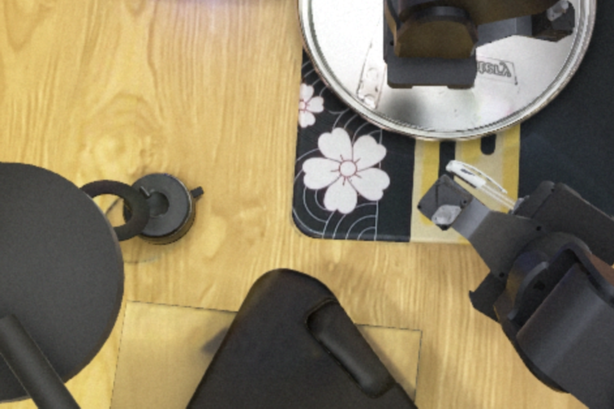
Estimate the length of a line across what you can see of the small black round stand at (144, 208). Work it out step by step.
Physical span ≈ 5.5 cm
Edge pixels: (140, 177), (149, 243)
Span in the image = √((149 − 140)² + (243 − 177)²) = 67 px
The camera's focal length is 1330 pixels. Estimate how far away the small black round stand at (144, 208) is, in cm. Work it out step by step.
Depth = focal length × physical span / span in the image = 1330 × 5.5 / 67 = 109.2 cm
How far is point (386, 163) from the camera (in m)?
1.12
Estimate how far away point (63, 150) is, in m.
1.13
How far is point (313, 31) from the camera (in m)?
1.14
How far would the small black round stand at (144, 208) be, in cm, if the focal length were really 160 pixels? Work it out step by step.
Depth = focal length × physical span / span in the image = 160 × 5.5 / 67 = 13.1 cm
